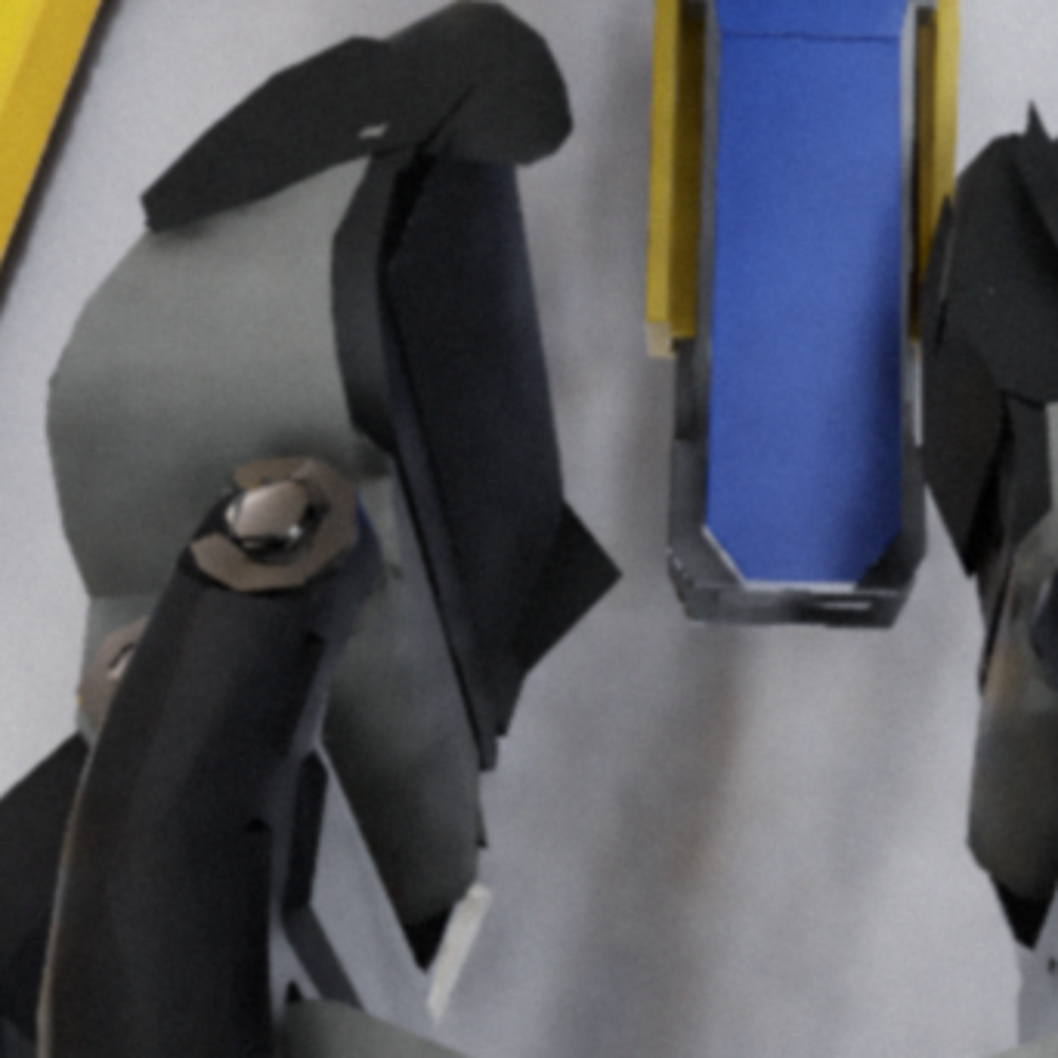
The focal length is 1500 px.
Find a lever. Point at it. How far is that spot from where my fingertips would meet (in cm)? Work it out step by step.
Where the fingertips would meet: at (748, 202), depth ≈ 13.2 cm
Lever: at (802, 51), depth ≈ 14.8 cm
Ahead = object depth - fingertip depth = 14.8 - 13.2 = 1.6 cm
Right of the fingertips ≈ 0.6 cm
Down from the fingertips ≈ -1.7 cm
Distance = √(ahead² + right² + down²) = √(1.6² + 0.6² + (-1.7)²) = 2.4 cm
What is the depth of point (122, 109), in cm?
24.3
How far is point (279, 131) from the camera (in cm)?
9.2
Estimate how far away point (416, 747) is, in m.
0.093
